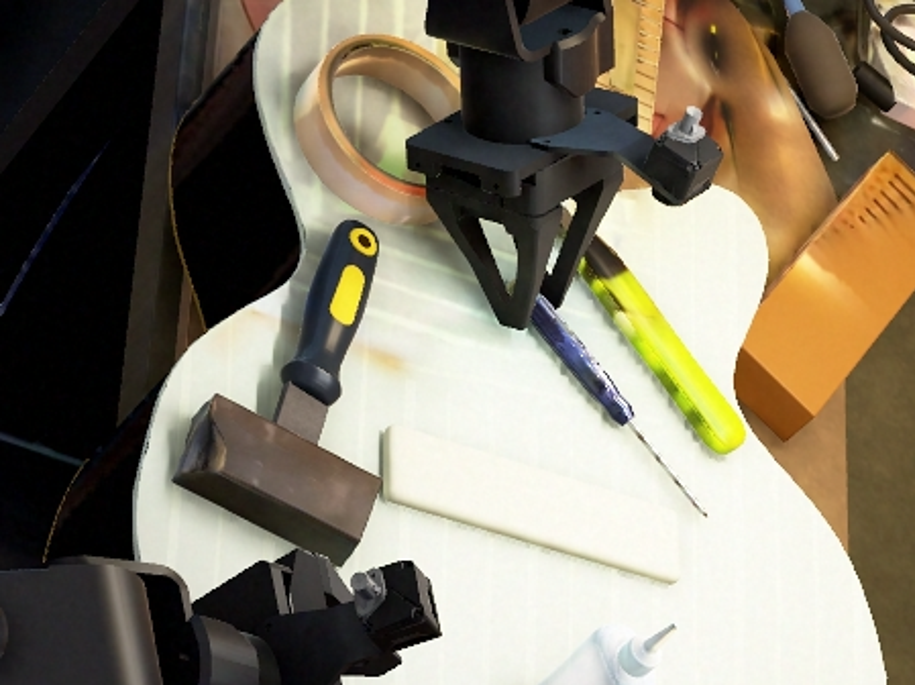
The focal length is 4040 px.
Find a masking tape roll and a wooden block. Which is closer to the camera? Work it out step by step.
Masking tape roll: pixel (318, 127), depth ≈ 189.2 cm
Wooden block: pixel (808, 365), depth ≈ 212.9 cm
Comparison: 189.2 < 212.9
Answer: masking tape roll
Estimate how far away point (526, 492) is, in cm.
185.9
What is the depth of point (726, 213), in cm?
204.2
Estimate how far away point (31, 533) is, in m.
2.968
